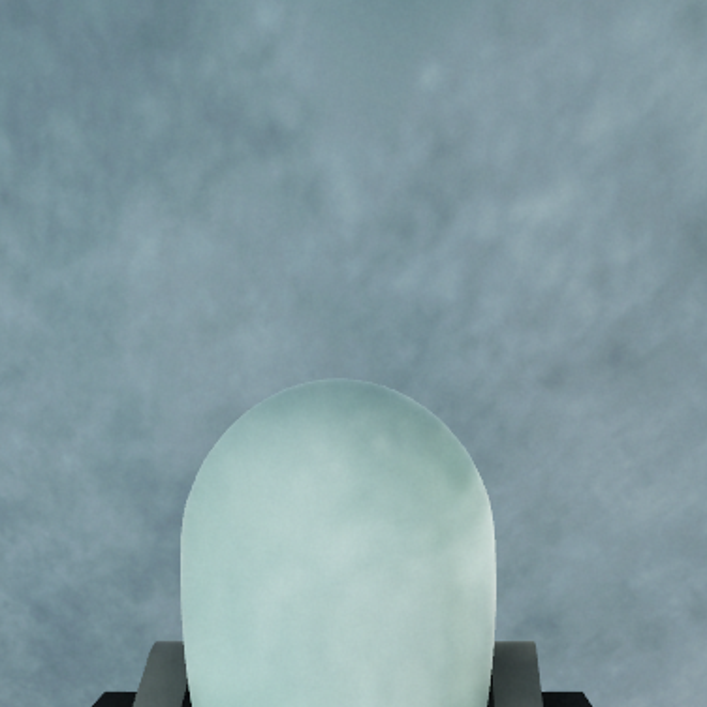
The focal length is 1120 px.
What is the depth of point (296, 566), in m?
0.097
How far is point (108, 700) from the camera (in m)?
0.120
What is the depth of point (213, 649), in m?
0.102
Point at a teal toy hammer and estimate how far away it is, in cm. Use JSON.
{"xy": [373, 495], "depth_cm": 9.8}
